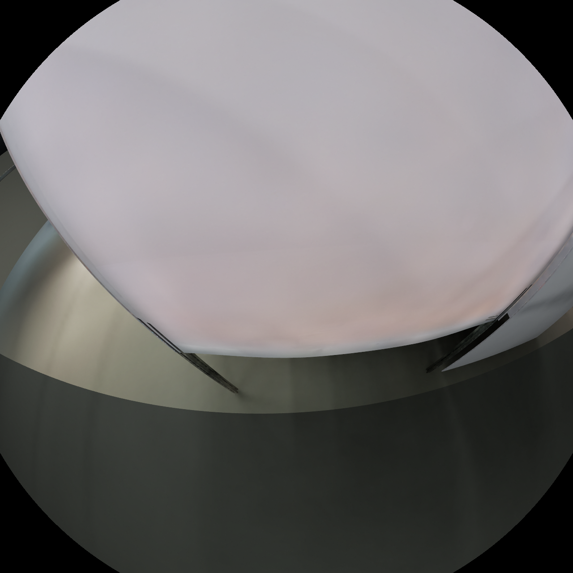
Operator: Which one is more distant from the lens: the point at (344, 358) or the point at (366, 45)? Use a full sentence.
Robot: Of the point at (344, 358) and the point at (366, 45), the one with the larger depth is the point at (344, 358).
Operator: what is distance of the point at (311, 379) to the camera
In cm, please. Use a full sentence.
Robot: The point at (311, 379) sits 126.9 cm from the camera.
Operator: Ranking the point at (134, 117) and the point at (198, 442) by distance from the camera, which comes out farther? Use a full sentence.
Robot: From the camera's viewpoint, the farther of the point at (134, 117) and the point at (198, 442) is the point at (198, 442).
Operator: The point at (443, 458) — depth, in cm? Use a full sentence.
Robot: The range from the camera to the point at (443, 458) is 83.6 cm.
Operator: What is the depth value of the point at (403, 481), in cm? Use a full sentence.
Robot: Looking through the camera, the point at (403, 481) is about 81.5 cm away.
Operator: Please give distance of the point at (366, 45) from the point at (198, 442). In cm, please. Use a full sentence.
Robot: The Euclidean distance from the point at (366, 45) to the point at (198, 442) measures 159.5 cm.
